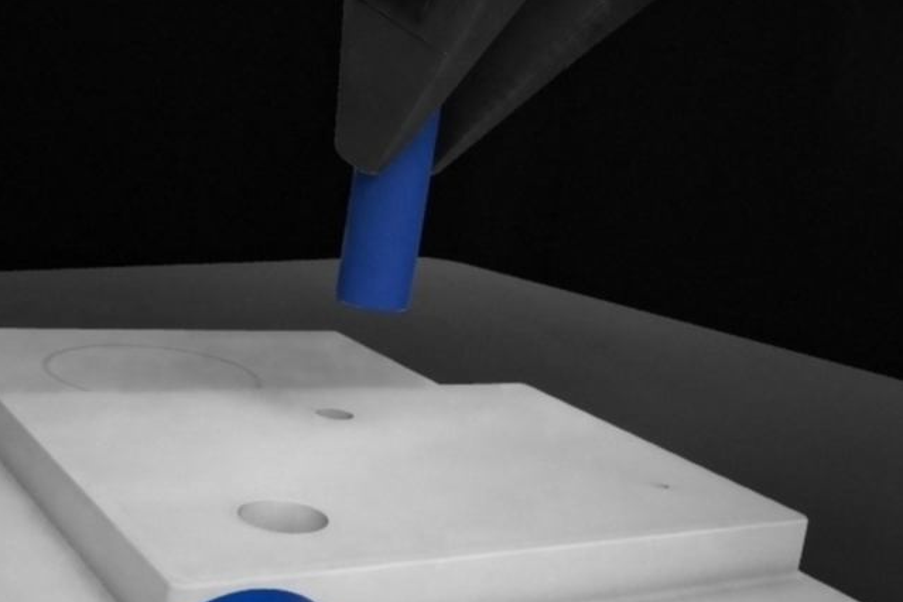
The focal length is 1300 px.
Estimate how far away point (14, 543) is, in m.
0.245
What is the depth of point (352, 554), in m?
0.228
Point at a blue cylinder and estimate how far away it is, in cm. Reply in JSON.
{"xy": [369, 219], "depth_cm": 26.9}
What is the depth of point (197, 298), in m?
0.519
